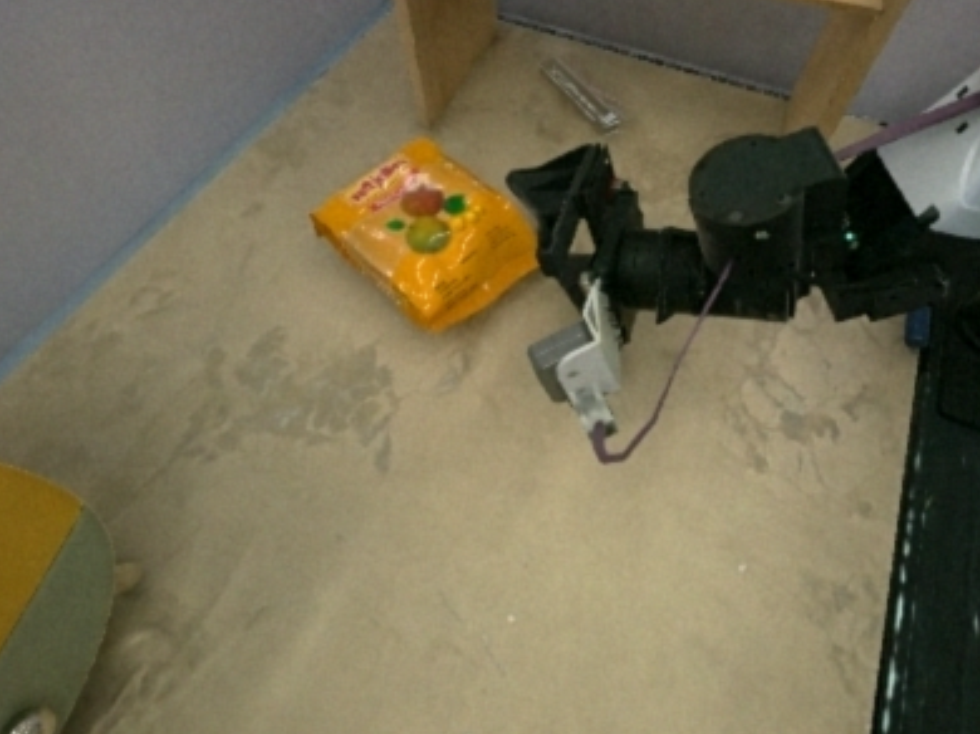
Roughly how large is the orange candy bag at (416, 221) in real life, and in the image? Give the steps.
True size ~ 15.9 cm
Edges: (377, 168), (482, 308)
Size in the image = sqrt((482 - 377)**2 + (308 - 168)**2) = 175 px
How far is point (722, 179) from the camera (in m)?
0.275
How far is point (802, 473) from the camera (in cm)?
42.1
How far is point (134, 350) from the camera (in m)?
0.471
